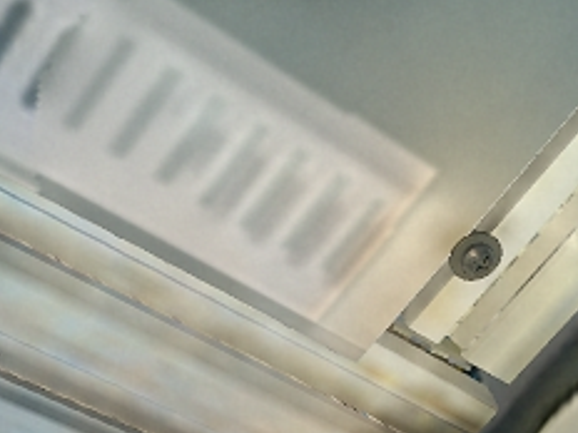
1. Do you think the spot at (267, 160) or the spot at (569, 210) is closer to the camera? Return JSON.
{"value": "spot at (267, 160)"}
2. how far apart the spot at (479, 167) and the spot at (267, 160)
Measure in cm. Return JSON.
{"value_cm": 4.8}
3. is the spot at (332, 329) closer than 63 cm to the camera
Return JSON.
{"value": true}
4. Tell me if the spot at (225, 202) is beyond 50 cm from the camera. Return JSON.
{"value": false}
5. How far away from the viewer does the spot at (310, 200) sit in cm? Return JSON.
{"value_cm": 24.4}
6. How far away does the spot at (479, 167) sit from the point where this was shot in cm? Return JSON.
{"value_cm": 25.0}
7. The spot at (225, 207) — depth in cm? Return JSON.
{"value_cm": 24.0}
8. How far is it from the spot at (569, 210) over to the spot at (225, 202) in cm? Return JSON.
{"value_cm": 9.0}
